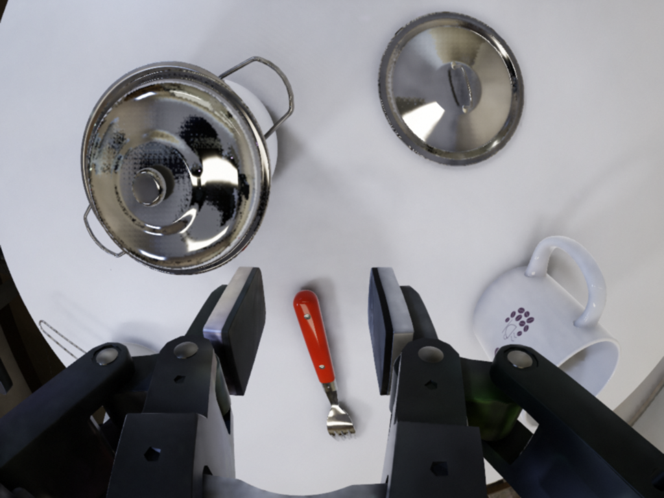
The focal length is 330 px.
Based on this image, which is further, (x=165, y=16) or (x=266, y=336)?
(x=266, y=336)

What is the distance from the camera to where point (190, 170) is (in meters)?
0.116

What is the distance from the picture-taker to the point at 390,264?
22.5 centimetres

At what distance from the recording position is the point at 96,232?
0.209m

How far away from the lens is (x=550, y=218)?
213mm

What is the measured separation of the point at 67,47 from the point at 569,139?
1.231ft

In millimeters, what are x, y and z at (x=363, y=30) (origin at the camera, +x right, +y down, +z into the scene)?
(19, -129, 163)

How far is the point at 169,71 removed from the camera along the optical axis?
0.110 m

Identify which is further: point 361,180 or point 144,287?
point 144,287

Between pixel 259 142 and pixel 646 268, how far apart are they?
39.0cm

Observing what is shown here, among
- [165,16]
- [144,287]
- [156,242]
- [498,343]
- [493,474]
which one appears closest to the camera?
[156,242]

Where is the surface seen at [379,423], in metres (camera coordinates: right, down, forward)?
(0.048, 0.177, 0.298)

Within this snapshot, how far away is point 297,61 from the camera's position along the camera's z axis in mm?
170

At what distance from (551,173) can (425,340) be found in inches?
8.17

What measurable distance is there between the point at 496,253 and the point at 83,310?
0.357 metres

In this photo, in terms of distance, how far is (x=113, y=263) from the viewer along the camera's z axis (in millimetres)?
220

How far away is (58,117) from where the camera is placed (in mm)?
171

